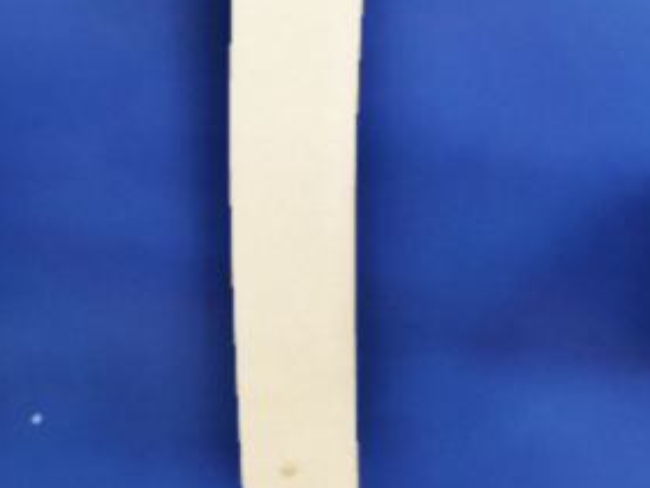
(1) For the log: distance between the spot at pixel <195, 98> and the spot at pixel <623, 375> (millimeters)?
Solution: 48 millimeters.
(2) For the log: distance between the spot at pixel <648, 433> and the spot at pixel <65, 366> (millimeters)?
Solution: 56 millimeters.
(3) For the log: distance between the spot at pixel <637, 121> and the spot at pixel <239, 169> (millimeters)?
Solution: 36 millimeters.
(4) Tell me the distance between the camera and the spot at pixel <65, 366>. I need it in millimeters.
Solution: 93 millimeters.
(5) Find the depth of the spot at pixel <306, 357>. I need it in millimeters.
Solution: 83 millimeters.
(6) What distance separates the spot at pixel <648, 433> from the camera (millimeters)?
Solution: 98 millimeters.
(7) What's the depth of the spot at pixel <239, 169> in this frame (millimeters)?
Solution: 79 millimeters.
